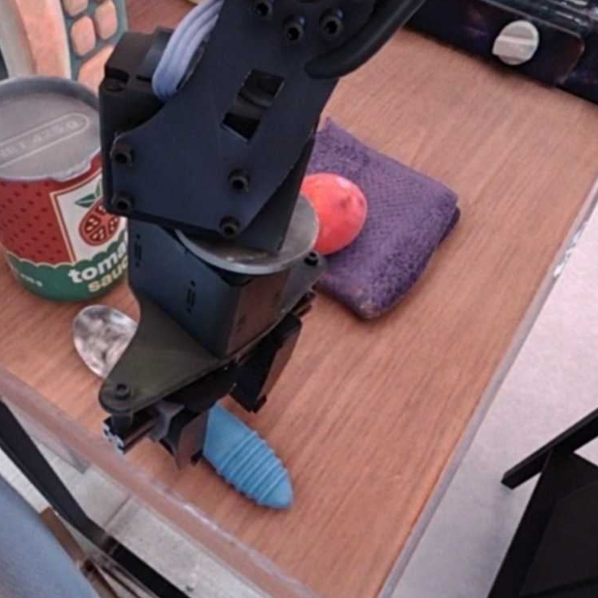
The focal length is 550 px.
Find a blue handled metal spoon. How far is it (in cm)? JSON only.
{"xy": [239, 454], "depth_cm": 23.4}
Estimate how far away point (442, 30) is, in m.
0.411
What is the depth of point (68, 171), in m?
0.217
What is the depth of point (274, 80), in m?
0.121
